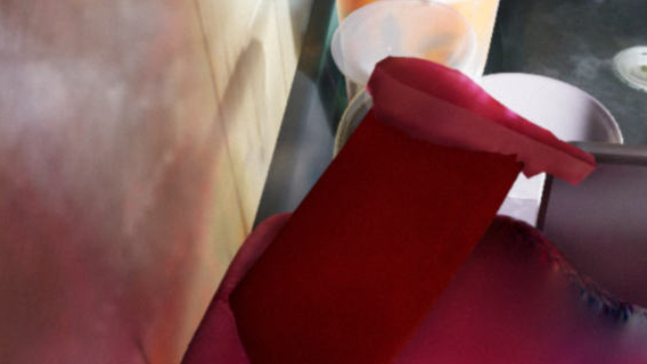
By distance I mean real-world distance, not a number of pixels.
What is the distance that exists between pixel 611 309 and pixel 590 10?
1.709 feet

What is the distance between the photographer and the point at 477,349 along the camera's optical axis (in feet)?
0.778

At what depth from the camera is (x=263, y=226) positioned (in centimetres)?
22.6

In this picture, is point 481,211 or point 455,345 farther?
point 455,345

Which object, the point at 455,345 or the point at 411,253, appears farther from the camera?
the point at 455,345

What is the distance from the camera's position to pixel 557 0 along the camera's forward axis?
2.231 feet

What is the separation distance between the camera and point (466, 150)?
19.8cm

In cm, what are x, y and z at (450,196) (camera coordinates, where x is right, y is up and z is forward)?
(3.4, -0.4, 20.2)

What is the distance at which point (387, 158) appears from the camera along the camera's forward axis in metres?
0.197

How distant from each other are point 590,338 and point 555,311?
0.013 m

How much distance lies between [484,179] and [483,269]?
34 millimetres

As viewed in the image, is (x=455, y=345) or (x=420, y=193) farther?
(x=455, y=345)

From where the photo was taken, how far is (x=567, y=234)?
22.6 cm

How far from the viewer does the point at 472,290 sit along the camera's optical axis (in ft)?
0.748

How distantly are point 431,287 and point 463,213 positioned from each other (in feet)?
0.077

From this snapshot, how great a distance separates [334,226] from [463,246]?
0.036 meters

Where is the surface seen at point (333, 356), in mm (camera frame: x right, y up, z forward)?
(3, -49, 216)

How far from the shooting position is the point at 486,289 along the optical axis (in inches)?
8.90

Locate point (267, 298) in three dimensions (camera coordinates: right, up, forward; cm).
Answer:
(-1.5, -3.2, 20.9)

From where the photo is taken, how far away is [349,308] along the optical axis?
21.2cm
